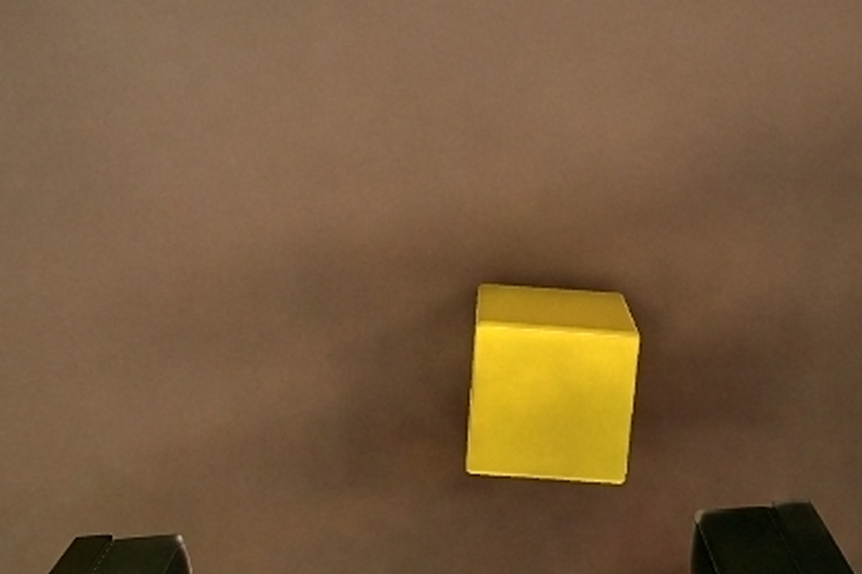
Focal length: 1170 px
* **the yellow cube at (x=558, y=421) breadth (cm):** 4.9
